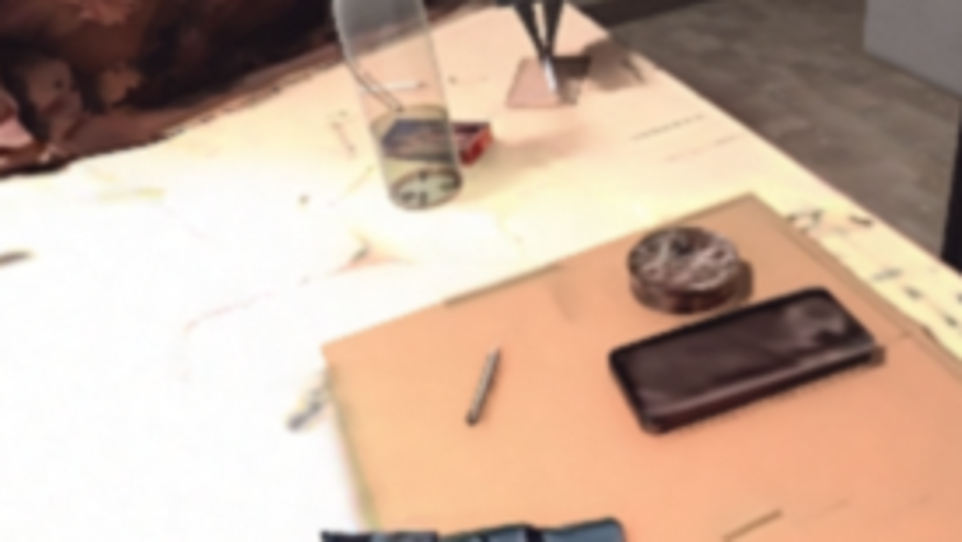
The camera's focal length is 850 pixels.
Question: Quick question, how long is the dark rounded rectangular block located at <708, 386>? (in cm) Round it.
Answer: 17 cm

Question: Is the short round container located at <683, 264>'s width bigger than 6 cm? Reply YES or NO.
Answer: YES

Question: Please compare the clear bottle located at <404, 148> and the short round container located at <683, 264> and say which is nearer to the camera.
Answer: the short round container

